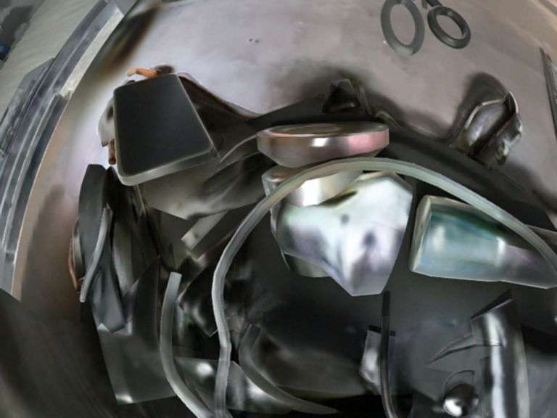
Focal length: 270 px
- viewer distance to the black phone @ (x=171, y=125) (inches): 7.8
- viewer distance to point (x=421, y=208) (inches): 6.4
- farther from viewpoint point (x=302, y=124) vs point (x=394, y=178): point (x=302, y=124)
